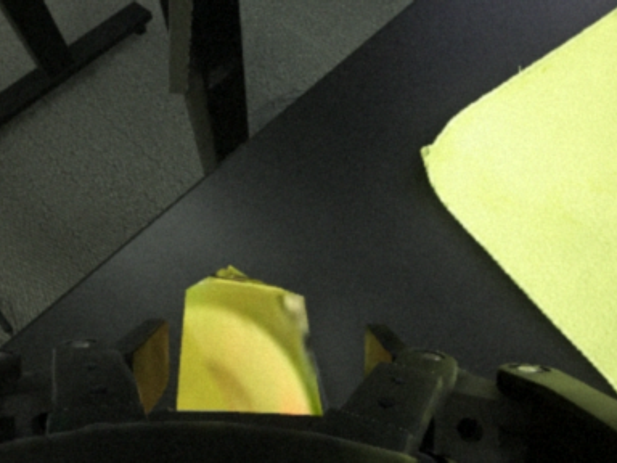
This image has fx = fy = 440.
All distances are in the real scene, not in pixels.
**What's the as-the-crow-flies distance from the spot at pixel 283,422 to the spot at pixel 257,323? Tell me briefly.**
approx 67 mm

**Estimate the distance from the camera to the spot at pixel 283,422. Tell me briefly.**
I'd say 75 mm.

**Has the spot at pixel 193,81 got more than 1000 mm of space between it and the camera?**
no

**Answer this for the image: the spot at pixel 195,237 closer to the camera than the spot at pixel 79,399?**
no

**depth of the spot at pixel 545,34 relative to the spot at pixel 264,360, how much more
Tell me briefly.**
I'd say 159 mm.

